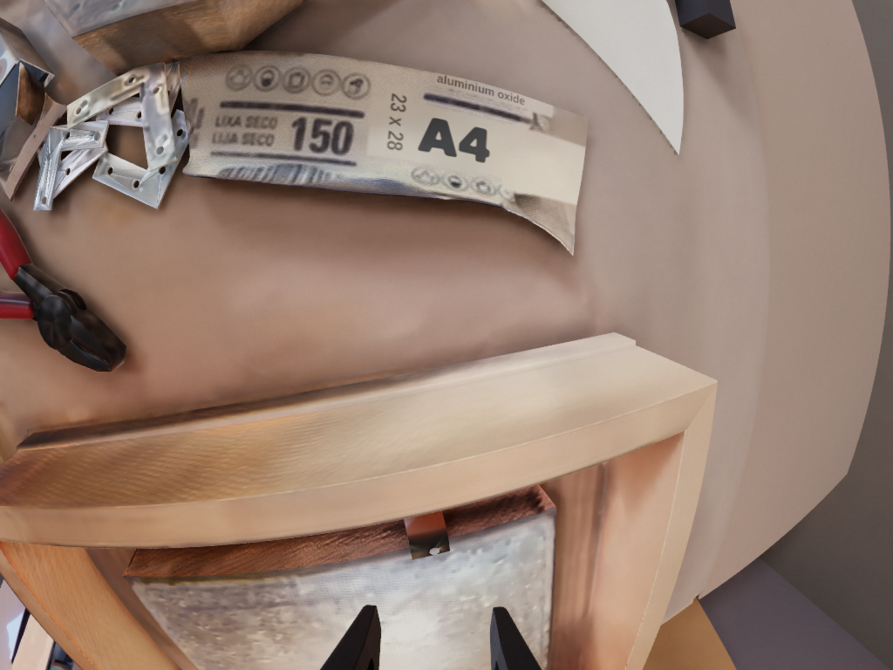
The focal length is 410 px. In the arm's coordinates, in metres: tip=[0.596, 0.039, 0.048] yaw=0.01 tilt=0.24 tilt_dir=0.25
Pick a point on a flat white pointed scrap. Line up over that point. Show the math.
Flat white pointed scrap: at (624, 24)
Where the gripper would land: (400, 486)
Error right in the image ~ 0.117 m
Error up in the image ~ 0.214 m
Image right, in the arm's axes = (cos(yaw), sin(yaw)) = (cos(0.01), sin(0.01)) = (1.000, 0.010)
Image up, in the arm's axes = (-sin(yaw), cos(yaw)) = (-0.010, 1.000)
Move = error right * image right + error up * image up = 0.117 * (1.000, 0.010) + 0.214 * (-0.010, 1.000) = (0.115, 0.215) m
Goal = tip + move = (0.596, 0.039) + (0.115, 0.215) = (0.711, 0.254) m
Length of the move = sqrt(0.115**2 + 0.215**2) = 0.244 m
Lined up before moving (within 0.02 m)? 0.244 >= 0.02, so no
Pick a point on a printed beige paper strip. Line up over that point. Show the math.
Printed beige paper strip: at (263, 127)
Where the gripper would land: (400, 486)
Error right in the image ~ -0.048 m
Error up in the image ~ 0.144 m
Image right, in the arm's axes = (cos(yaw), sin(yaw)) = (cos(0.01), sin(0.01)) = (1.000, 0.010)
Image up, in the arm's axes = (-sin(yaw), cos(yaw)) = (-0.010, 1.000)
Move = error right * image right + error up * image up = -0.048 * (1.000, 0.010) + 0.144 * (-0.010, 1.000) = (-0.049, 0.144) m
Goal = tip + move = (0.596, 0.039) + (-0.049, 0.144) = (0.547, 0.183) m
Length of the move = sqrt((-0.049)**2 + 0.144**2) = 0.152 m
Lined up before moving (within 0.02 m)? 0.152 >= 0.02, so no
